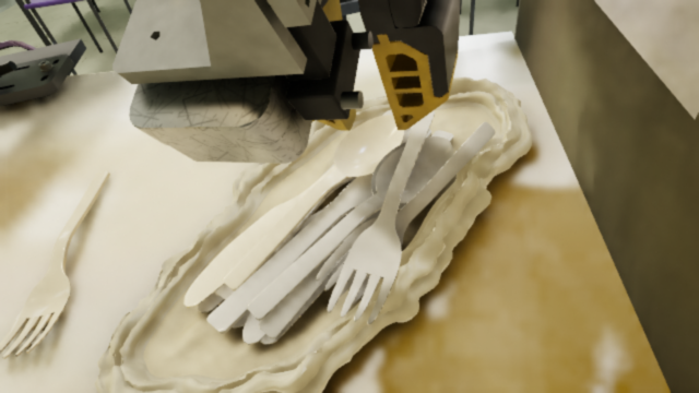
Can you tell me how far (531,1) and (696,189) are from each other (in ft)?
0.715

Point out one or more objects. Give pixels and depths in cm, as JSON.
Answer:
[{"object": "utensil", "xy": [330, 238], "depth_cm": 19.5}, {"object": "fork", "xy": [366, 258], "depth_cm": 19.0}]

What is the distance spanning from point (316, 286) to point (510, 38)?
28.3 cm

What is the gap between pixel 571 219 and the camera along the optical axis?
210 mm

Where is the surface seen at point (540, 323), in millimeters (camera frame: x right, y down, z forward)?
(80, 53, 174)

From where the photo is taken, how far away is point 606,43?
188 millimetres

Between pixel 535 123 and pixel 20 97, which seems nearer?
pixel 535 123

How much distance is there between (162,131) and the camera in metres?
0.104

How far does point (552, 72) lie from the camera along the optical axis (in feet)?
0.861

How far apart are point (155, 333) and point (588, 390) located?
18.1 centimetres

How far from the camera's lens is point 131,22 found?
4.19 inches

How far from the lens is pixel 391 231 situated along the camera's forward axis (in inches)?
7.63

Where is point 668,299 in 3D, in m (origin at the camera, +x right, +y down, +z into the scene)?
(0.114, 0.037, 0.149)

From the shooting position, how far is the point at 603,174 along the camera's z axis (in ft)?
0.647

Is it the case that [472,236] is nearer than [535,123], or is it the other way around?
[472,236]

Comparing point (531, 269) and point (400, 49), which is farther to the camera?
point (531, 269)

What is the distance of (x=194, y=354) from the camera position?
184 millimetres

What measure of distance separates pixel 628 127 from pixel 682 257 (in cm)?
5.8
